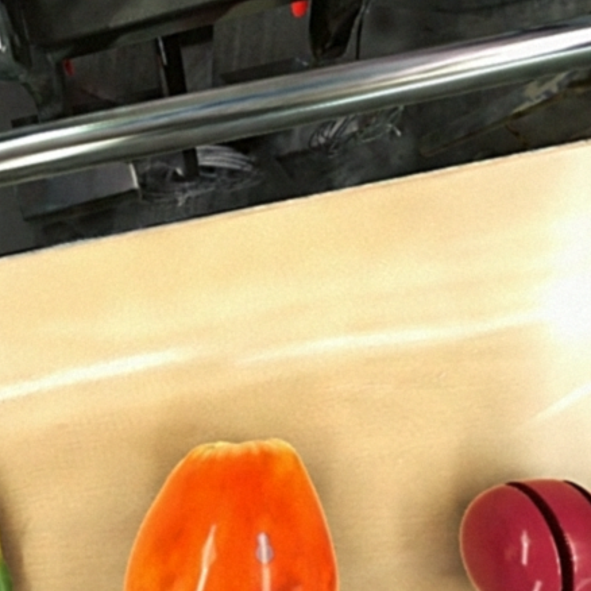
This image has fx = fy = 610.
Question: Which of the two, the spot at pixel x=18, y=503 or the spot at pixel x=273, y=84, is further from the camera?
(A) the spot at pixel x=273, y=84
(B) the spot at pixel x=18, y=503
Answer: A

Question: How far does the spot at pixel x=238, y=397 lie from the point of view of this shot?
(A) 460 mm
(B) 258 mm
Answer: B

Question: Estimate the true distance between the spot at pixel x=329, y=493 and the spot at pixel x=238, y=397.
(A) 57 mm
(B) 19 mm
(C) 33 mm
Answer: A

